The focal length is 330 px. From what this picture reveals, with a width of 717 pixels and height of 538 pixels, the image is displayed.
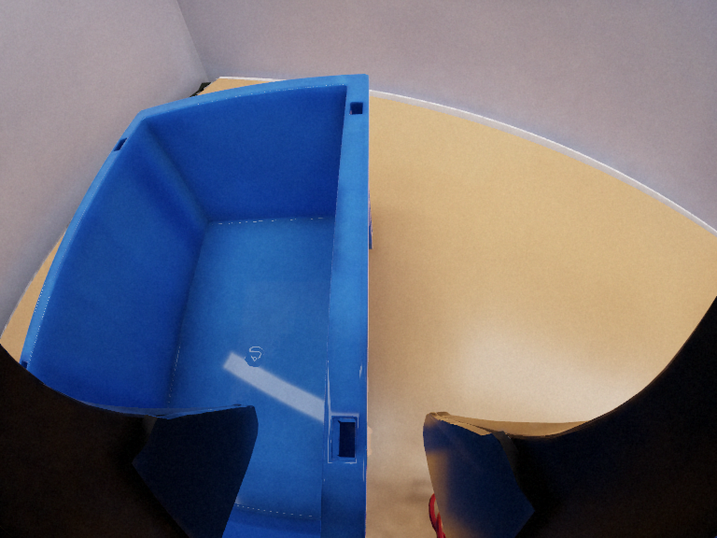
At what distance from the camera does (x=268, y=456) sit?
0.17 m

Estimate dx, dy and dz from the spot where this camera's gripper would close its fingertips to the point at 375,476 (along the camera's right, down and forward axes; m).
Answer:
(0.016, 0.073, 0.063)

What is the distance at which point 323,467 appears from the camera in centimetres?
7.3

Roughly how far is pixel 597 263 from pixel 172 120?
325mm

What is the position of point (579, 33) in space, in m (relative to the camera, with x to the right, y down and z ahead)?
(0.188, -0.200, 0.187)

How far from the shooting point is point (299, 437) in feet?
0.57

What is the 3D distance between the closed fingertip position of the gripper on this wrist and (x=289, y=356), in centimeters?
10.5

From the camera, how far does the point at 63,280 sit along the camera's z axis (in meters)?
0.11

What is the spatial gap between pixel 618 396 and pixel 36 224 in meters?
0.61

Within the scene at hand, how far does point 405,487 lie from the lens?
0.16 meters

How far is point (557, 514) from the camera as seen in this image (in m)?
0.03

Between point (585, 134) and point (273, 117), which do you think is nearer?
point (273, 117)

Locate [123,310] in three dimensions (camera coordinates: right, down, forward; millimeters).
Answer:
(-132, 23, 153)

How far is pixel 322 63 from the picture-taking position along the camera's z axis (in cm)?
34.4

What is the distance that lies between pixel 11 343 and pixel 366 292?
0.41 metres

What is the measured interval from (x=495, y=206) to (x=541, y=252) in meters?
0.05

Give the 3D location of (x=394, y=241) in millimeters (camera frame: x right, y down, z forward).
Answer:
(26, -20, 241)

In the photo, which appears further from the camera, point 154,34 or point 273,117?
point 154,34

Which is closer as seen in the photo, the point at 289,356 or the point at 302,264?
the point at 289,356

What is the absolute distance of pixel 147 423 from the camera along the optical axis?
0.05 metres

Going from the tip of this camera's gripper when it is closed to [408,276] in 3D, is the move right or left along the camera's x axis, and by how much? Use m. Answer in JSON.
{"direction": "right", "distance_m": 0.040}

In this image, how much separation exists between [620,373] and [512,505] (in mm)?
215

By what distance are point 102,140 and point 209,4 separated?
23.2 centimetres

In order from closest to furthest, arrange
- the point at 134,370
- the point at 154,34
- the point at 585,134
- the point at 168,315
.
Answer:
1. the point at 134,370
2. the point at 168,315
3. the point at 585,134
4. the point at 154,34

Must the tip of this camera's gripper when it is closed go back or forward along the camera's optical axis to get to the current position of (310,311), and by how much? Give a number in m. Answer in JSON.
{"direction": "forward", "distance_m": 0.113}

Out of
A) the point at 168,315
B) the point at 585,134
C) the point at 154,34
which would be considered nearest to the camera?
the point at 168,315

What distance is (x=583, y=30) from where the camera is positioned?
0.597 feet
